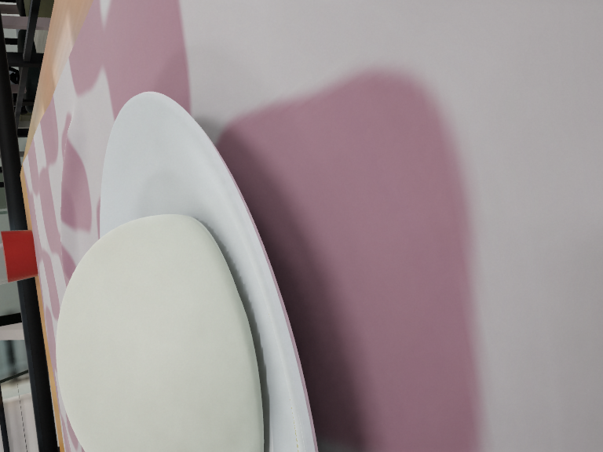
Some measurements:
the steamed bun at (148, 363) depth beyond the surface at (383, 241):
0.024 m
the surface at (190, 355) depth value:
0.111 m
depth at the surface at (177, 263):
0.120 m
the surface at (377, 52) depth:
0.083 m
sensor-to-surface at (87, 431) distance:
0.124 m
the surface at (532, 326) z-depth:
0.065 m
